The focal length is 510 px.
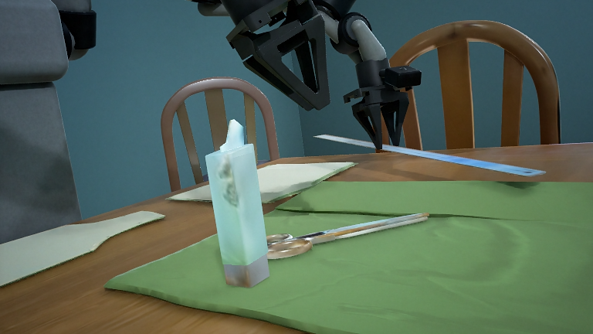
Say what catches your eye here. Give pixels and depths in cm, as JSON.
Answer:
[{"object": "ruler", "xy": [476, 162], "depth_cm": 65.0}, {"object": "wooden chair", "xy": [501, 34], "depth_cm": 105.2}, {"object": "tall square container", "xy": [255, 270], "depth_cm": 40.7}, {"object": "silver scissors", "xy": [285, 240], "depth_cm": 49.6}, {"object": "pale rectangular block", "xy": [238, 209], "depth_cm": 39.2}]

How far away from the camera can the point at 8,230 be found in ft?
2.476

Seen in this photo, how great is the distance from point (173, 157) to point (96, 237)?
3.925ft

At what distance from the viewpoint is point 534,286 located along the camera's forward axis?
1.104 feet

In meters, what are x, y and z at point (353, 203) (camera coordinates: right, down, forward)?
(0.069, 0.044, 0.617)

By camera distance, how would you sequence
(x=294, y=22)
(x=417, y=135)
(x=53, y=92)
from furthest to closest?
(x=417, y=135) → (x=53, y=92) → (x=294, y=22)

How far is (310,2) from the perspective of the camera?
1.441ft

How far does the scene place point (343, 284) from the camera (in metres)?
0.383

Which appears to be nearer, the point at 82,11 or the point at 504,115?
the point at 82,11

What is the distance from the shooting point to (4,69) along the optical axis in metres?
0.731

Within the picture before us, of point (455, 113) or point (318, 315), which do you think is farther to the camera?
point (455, 113)

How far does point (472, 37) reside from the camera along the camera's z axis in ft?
3.571

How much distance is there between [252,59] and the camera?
0.481 meters

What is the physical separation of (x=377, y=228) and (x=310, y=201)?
165 millimetres

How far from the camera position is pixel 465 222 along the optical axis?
0.499 m

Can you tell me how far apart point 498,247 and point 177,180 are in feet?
5.078

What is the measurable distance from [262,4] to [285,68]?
0.057 m

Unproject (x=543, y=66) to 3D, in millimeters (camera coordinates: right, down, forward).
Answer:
(490, -200, 1008)
